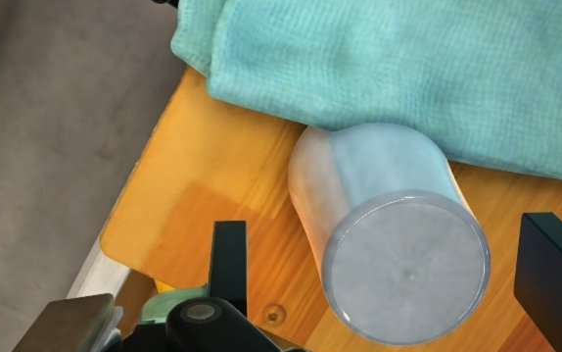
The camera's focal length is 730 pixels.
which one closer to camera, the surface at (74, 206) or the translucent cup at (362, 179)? The translucent cup at (362, 179)
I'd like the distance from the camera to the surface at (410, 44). Around 203 mm
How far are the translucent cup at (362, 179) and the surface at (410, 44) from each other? Around 53 mm
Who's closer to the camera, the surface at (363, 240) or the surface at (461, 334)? The surface at (363, 240)
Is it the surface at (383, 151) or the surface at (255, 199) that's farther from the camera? The surface at (255, 199)
